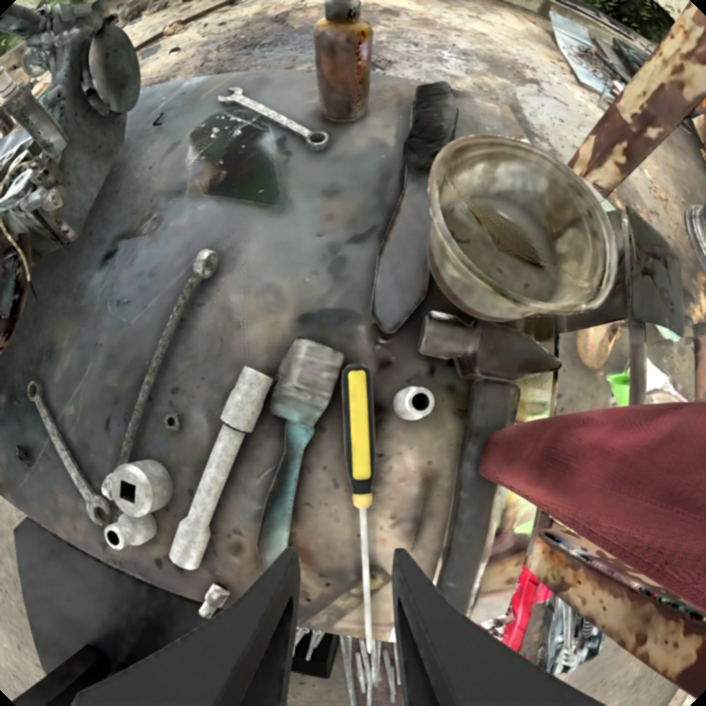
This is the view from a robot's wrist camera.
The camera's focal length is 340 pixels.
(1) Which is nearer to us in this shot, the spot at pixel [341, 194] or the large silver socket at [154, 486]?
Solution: large silver socket at [154, 486]
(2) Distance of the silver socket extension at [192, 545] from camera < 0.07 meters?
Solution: no
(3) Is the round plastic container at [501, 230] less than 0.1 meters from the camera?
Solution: no
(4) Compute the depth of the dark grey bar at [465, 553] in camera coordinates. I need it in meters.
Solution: 0.184
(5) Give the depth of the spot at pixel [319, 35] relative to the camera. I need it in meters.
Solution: 0.172
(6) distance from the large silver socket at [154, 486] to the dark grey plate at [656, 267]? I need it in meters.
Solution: 0.434
